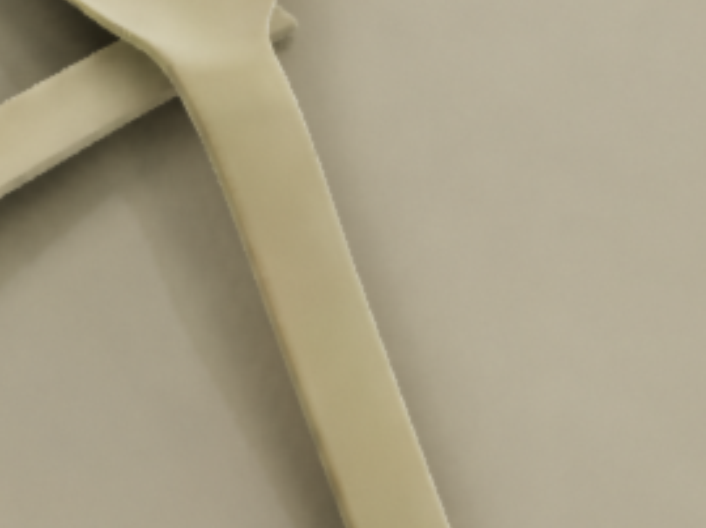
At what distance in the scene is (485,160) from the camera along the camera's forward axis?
1.582ft

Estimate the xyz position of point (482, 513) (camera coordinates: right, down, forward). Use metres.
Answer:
(0.014, 0.026, 0.445)

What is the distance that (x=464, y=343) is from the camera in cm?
46.2

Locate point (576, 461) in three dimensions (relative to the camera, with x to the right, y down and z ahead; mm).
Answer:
(24, 21, 452)

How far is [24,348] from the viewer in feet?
1.486

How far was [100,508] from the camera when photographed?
439 mm

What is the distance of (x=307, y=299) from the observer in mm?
447

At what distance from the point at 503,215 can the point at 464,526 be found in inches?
1.85

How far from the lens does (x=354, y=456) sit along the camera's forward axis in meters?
0.437

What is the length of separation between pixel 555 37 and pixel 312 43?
0.029 metres

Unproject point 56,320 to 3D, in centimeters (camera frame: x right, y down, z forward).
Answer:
(-3.2, 0.6, 45.7)

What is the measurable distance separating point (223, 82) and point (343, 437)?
1.87 inches

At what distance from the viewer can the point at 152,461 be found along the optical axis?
44.4 cm

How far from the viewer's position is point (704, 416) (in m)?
0.459

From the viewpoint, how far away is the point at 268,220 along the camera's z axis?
452 millimetres
